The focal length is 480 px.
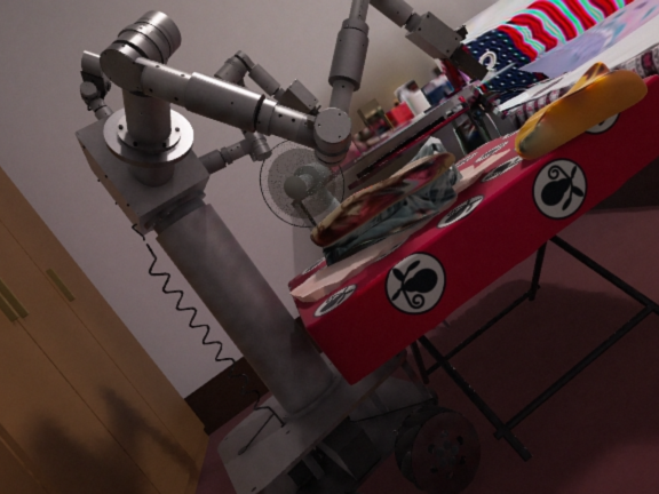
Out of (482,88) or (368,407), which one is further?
(482,88)

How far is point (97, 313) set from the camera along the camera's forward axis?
89.16 inches

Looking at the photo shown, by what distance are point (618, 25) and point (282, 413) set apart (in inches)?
94.74

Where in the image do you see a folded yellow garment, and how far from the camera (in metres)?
(550, 122), 0.868 metres

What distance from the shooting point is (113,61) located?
2.599 ft

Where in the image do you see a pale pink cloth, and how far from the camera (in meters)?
[372, 253], 1.002 meters

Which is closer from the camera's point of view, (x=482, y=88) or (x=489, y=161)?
(x=489, y=161)

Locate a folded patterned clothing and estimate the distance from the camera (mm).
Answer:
[427,172], 943 mm

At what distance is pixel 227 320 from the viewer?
1.181 metres

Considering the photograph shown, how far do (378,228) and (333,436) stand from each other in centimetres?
50.4

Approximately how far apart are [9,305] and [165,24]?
3.990ft

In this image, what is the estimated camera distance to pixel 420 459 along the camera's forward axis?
0.993 meters

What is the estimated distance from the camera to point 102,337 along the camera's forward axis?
214.1 centimetres

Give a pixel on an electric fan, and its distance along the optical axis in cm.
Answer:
(287, 189), 181.7 cm

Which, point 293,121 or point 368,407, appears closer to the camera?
point 293,121

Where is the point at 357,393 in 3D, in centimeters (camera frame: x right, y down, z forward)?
(6.5, 33.5, 109.1)

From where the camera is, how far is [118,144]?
0.959 m

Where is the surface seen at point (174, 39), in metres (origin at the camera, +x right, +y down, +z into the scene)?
(-0.271, -0.364, 0.862)

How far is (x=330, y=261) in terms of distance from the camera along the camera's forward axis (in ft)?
3.794

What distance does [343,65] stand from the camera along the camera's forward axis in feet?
2.779

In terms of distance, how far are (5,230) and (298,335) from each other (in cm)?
146.3
